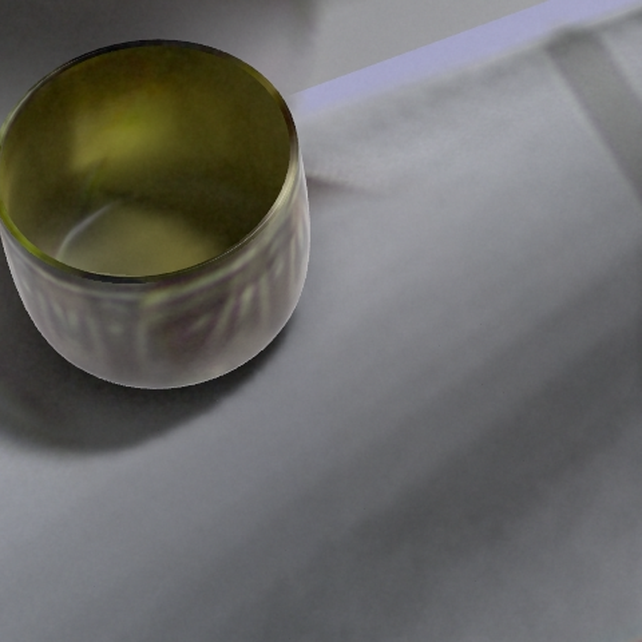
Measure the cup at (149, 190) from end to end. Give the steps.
True size ≈ 6.1 cm
Edges: (120, 42), (188, 384)
Size in pixels = √((188 - 120)² + (384 - 42)²) = 349 px
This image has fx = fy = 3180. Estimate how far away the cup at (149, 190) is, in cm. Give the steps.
Depth = focal length × true size / size in pixels = 3180 × 6.1 / 349 = 55.6 cm
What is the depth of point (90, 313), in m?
0.530
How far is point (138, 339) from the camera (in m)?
0.533
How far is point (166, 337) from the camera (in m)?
0.533
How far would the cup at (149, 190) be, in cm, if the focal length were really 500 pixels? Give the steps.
Depth = focal length × true size / size in pixels = 500 × 6.1 / 349 = 8.7 cm
